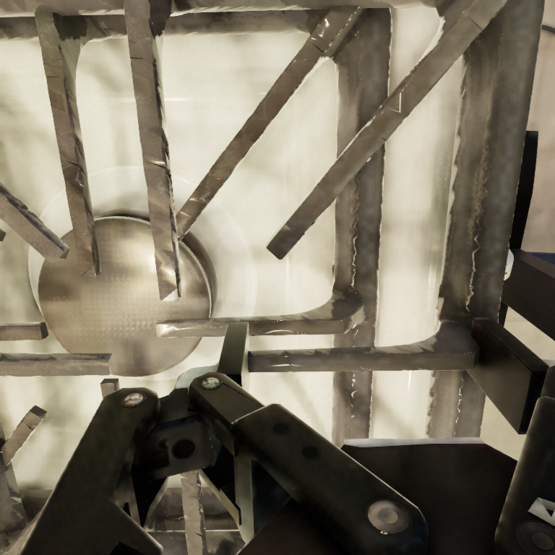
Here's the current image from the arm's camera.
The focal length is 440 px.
**Question:** How far away from the viewer does the stove grate at (480, 251) sit? Round it.
**Answer:** 6 inches.

**Question:** What's the depth of point (263, 550) in this frame? Round it.
**Answer:** 3 inches.

**Question:** Not the pixel distance, the real one: how far is the stove grate at (480, 251) from point (87, 291)? Round it.
**Answer:** 7 inches.

**Question:** Please report the distance between the lens and point (87, 291). Round it.
**Answer:** 8 inches.

**Question:** What's the camera depth reading for point (449, 268)? Round it.
**Answer:** 7 inches.

